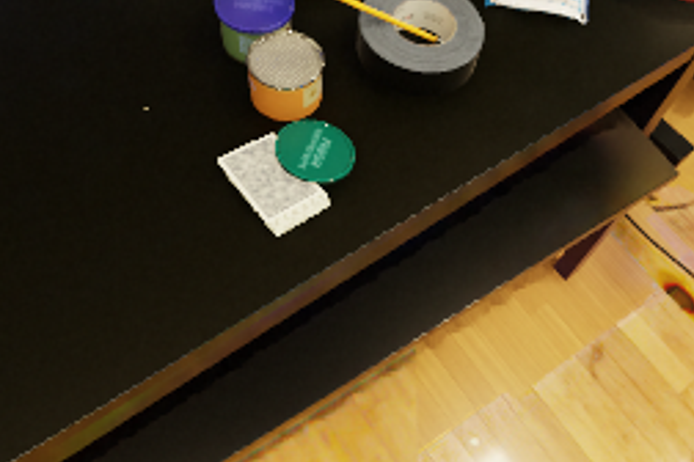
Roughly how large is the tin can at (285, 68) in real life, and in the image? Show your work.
Physical size: about 10.5 cm
Opposite edges: (285, 30), (285, 123)
Size in the image = 123 - 30 = 93 px
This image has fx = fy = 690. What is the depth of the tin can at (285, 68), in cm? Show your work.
Distance = focal length * physical size / size in the image = 690 * 10.5 / 93 = 77.9 cm
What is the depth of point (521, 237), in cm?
110.5
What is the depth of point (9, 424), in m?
0.591
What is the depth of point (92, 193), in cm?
71.1
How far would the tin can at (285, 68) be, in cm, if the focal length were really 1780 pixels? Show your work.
Distance = focal length * physical size / size in the image = 1780 * 10.5 / 93 = 201.0 cm
